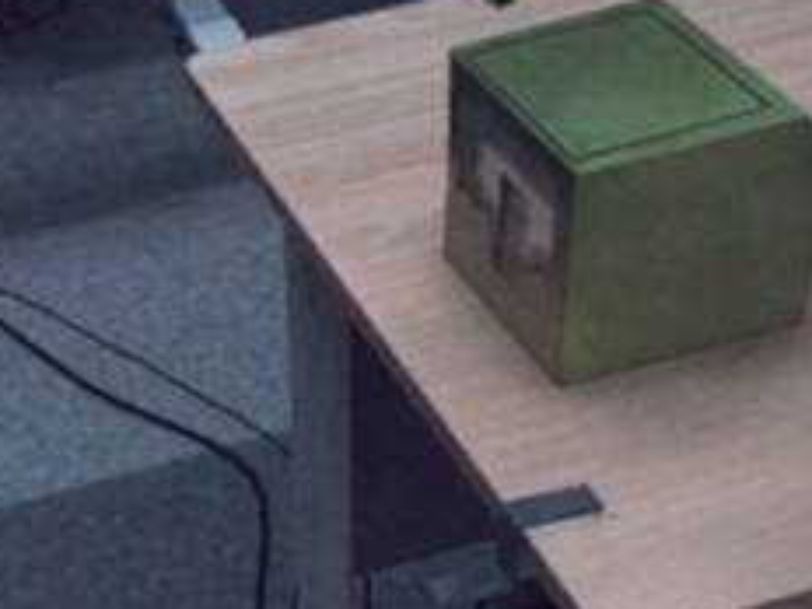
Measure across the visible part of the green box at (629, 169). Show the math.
Real size ≈ 18.8 cm
Endpoints: (588, 11), (678, 359)
Size in the image = √((678 - 588)² + (359 - 11)²) = 359 px
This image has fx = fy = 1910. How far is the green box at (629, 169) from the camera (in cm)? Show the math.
Depth = focal length × real size / size in the image = 1910 × 18.8 / 359 = 100.0 cm
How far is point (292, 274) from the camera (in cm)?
122.0
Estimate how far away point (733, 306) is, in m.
0.965
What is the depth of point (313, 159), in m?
1.152
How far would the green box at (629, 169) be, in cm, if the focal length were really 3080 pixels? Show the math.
Depth = focal length × real size / size in the image = 3080 × 18.8 / 359 = 161.3 cm
